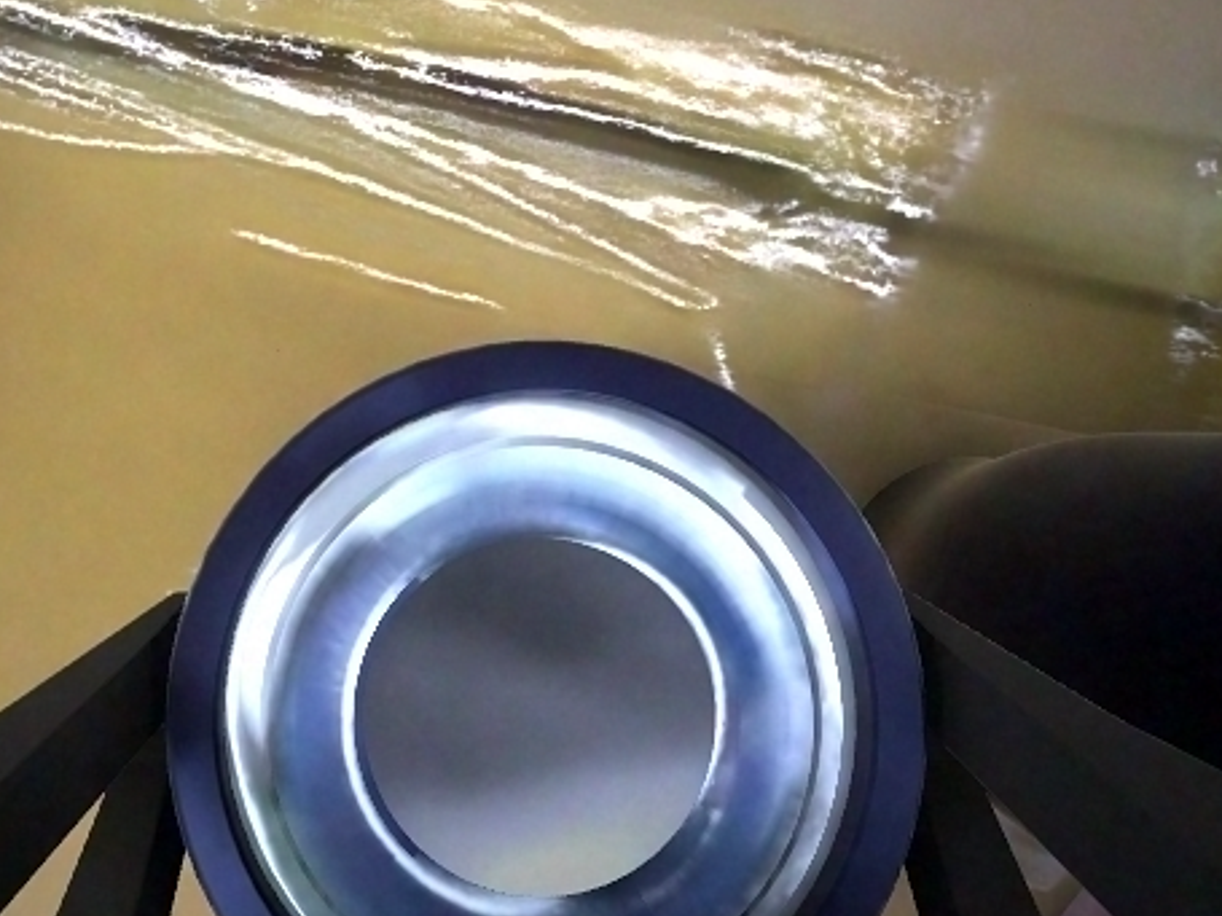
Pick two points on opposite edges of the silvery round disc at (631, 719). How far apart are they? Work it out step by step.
Actual span ≈ 5.8 cm
Edge pixels: (226, 719), (856, 719)
Span in pixels = 856 - 226 = 630 px
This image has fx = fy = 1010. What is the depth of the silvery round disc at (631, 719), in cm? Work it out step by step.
Depth = focal length * actual span / span in pixels = 1010 * 5.8 / 630 = 9.3 cm
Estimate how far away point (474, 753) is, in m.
0.09
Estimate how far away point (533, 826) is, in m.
0.09
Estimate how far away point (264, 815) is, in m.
0.09
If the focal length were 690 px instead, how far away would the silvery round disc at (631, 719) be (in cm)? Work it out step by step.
Depth = focal length * actual span / span in pixels = 690 * 5.8 / 630 = 6.4 cm
